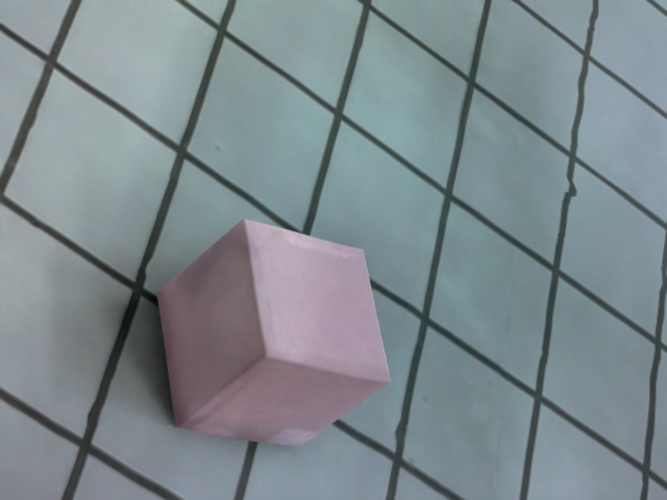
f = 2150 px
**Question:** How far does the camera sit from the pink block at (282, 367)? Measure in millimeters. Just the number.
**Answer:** 462

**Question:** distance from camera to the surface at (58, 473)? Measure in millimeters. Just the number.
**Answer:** 451

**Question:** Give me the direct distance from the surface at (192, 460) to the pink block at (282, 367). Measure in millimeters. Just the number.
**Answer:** 33

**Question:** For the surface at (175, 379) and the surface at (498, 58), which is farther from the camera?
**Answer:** surface at (498, 58)

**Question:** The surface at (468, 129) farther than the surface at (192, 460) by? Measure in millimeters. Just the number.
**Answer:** 131

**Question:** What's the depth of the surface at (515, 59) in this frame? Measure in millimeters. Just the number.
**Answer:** 640

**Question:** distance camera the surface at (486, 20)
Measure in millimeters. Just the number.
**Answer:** 641

